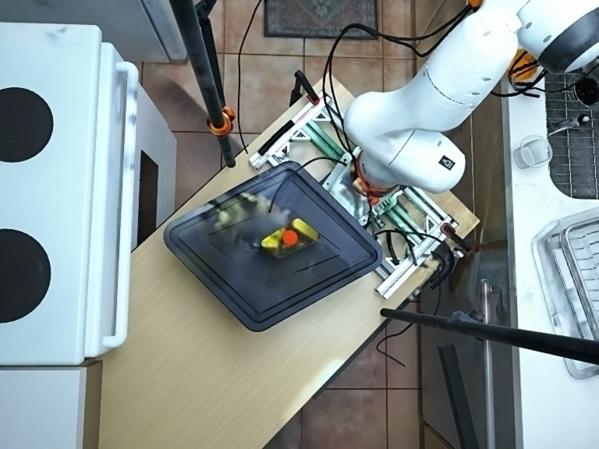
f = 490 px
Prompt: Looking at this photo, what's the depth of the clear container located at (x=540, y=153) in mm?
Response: 1121mm from the camera.

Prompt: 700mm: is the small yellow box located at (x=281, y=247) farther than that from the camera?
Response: yes

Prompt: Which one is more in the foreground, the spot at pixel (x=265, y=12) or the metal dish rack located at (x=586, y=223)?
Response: Closer: the metal dish rack located at (x=586, y=223)

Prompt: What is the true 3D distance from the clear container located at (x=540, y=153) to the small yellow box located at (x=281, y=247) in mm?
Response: About 632mm.

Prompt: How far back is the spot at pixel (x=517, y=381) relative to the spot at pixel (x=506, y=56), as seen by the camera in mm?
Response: The gap is 409mm.

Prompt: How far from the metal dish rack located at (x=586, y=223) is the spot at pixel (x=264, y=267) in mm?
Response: Around 681mm.

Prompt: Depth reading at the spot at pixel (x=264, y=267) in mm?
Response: I'd say 1089mm.

